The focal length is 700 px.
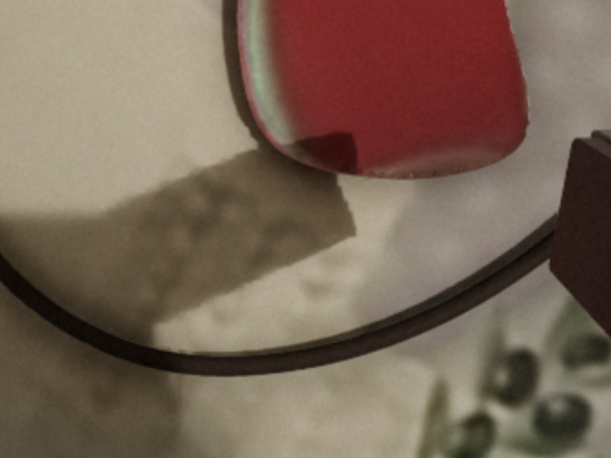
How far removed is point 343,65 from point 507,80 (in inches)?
1.24

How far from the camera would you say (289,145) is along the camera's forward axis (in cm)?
13.9

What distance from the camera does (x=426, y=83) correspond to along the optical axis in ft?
0.459

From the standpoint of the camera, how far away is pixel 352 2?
0.463ft

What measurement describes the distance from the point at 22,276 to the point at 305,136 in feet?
0.204

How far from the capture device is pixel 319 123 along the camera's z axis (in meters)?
0.138

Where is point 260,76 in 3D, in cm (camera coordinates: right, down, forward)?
(-0.9, -3.0, 13.9)

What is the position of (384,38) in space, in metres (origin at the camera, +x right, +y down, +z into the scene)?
(0.015, -0.037, 0.141)

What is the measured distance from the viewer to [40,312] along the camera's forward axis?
0.133 meters

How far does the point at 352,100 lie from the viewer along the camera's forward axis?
13.9 centimetres

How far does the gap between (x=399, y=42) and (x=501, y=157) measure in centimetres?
3.0

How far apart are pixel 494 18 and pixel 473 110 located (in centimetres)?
1.9

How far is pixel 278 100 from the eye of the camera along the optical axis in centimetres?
13.9

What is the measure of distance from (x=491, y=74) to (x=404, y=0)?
0.073ft

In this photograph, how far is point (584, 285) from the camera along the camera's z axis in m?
0.092

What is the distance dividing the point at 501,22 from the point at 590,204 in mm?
64

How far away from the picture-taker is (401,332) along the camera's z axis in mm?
136

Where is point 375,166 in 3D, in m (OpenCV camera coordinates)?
(0.013, -0.012, 0.139)
